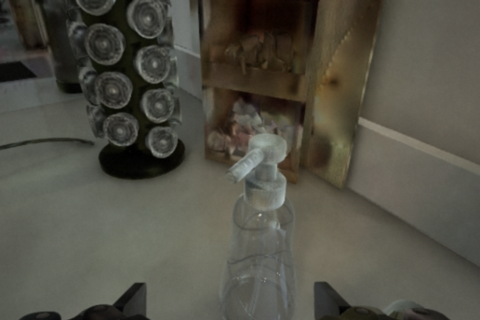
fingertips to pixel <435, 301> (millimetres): 264
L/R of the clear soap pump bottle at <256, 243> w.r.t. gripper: right
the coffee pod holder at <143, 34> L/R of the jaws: left
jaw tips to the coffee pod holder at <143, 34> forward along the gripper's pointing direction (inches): 9
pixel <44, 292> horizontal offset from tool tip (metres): left by 0.19
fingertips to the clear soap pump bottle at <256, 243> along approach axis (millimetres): 65
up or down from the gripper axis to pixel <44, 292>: down
